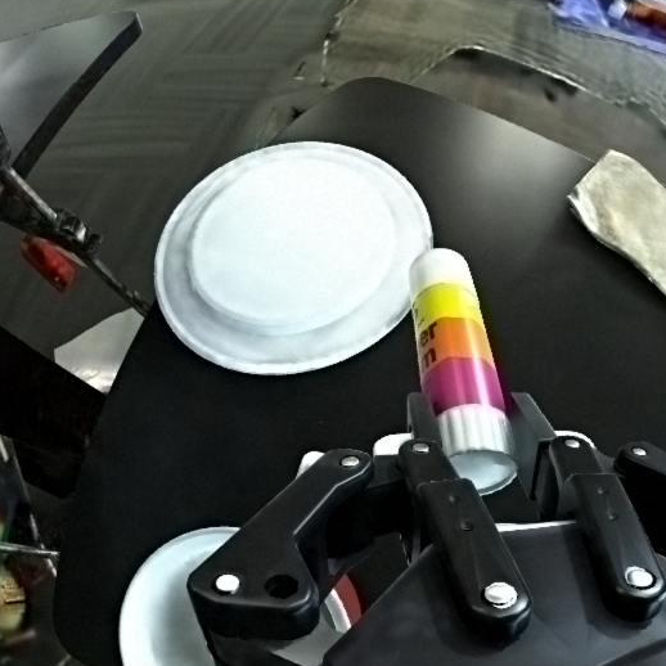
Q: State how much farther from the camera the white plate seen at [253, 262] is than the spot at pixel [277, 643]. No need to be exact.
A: My estimate is 0.24 m.
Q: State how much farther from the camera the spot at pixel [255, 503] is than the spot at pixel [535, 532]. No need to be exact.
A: My estimate is 0.18 m.
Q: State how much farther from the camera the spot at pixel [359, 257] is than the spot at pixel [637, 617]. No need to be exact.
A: My estimate is 0.25 m.
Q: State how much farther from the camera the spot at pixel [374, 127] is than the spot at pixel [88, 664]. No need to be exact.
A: My estimate is 0.15 m.
